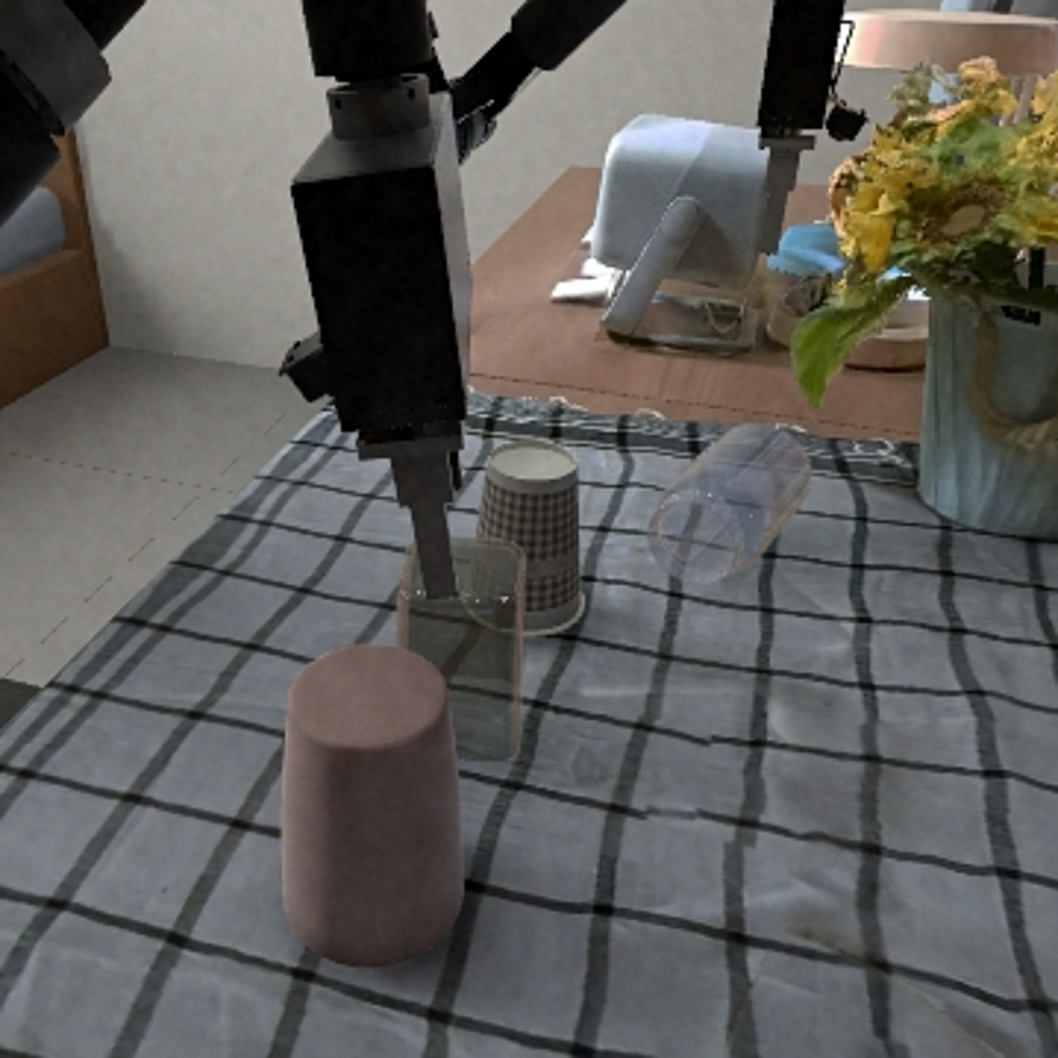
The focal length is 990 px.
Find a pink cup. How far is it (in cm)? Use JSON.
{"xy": [360, 856], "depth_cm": 35.5}
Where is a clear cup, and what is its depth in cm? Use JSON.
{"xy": [756, 480], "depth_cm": 59.3}
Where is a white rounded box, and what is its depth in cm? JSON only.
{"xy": [668, 198], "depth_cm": 89.6}
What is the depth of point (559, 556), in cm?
54.8
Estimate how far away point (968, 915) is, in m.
0.409
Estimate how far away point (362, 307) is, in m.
0.312
